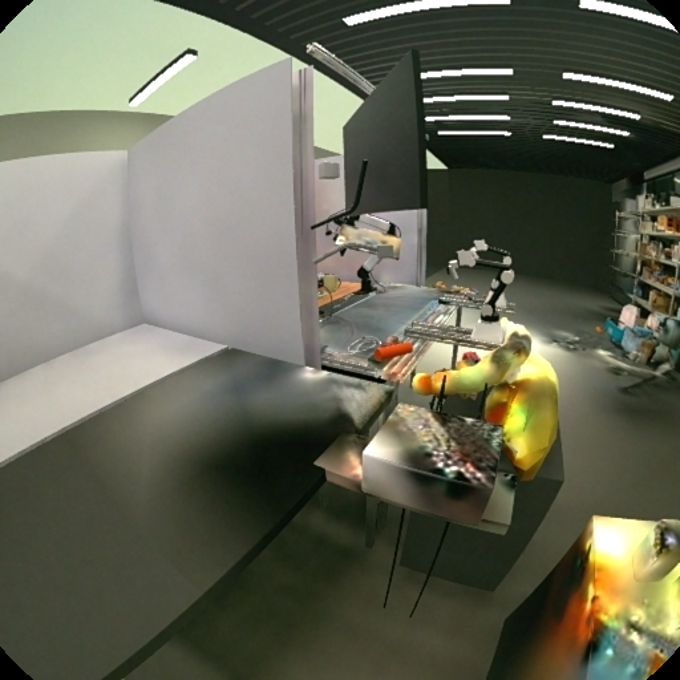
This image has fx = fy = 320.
How big is the depth gap between the surface at 488,602 and the surface at 213,644?
approx. 12.6 centimeters
How long would a straight line from the surface at 213,644 to the surface at 330,486 be?
approx. 91.5 centimeters
In this photo, does the surface at 266,140 lie less than 120 centimeters from the point the shot was taken from?
yes
